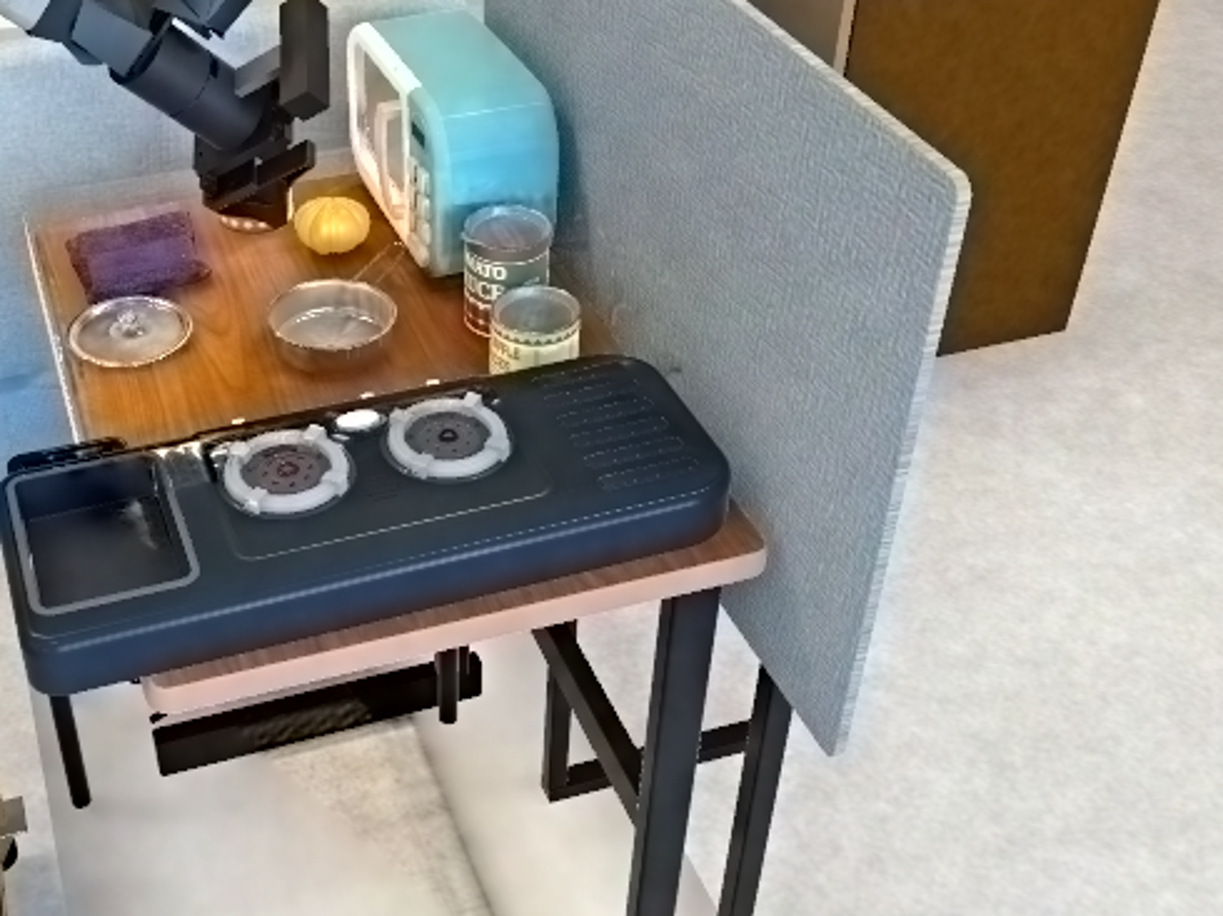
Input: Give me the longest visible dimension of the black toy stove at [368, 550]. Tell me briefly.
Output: About 0.47m, I think.
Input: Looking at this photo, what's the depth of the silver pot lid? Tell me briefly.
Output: The silver pot lid sits about 1.25m away.
